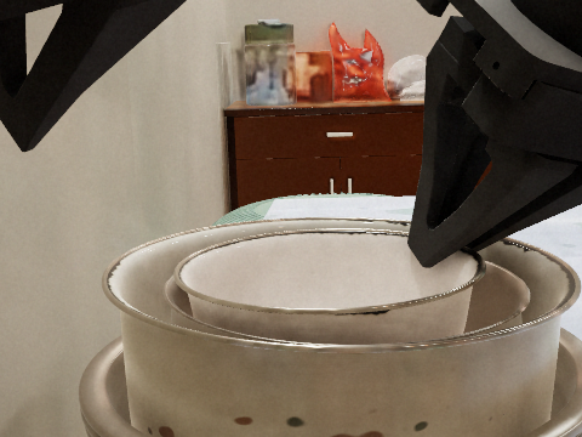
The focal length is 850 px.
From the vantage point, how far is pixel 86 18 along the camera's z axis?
155 millimetres

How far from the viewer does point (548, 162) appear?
10.30 inches

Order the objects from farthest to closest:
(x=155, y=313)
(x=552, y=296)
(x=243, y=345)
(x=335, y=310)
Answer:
(x=155, y=313), (x=552, y=296), (x=335, y=310), (x=243, y=345)

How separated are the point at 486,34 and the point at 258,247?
0.135 metres

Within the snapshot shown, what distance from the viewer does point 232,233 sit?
0.362m

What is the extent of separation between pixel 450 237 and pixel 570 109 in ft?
0.239

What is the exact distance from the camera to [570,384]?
291 millimetres

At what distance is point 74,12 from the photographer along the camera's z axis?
0.158 m

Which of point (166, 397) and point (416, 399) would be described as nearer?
point (416, 399)

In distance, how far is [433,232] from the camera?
316 mm

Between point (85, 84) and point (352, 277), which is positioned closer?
point (85, 84)

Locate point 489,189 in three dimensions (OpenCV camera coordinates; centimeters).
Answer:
(6.6, -0.9, 28.2)

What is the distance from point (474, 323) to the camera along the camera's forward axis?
13.24 inches

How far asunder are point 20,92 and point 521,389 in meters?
0.161

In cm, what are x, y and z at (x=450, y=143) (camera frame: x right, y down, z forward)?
(5.9, -2.7, 31.3)

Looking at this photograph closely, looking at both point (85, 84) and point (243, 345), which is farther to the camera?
point (243, 345)

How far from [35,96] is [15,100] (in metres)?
0.013

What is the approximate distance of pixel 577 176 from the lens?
282mm

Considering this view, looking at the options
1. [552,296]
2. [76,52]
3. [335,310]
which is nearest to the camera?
[76,52]

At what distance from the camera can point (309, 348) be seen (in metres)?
0.221

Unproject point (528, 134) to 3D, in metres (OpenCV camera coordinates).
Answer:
(0.070, -0.025, 0.249)

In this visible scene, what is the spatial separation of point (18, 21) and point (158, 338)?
0.328 feet

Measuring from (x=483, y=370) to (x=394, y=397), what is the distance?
0.027 meters
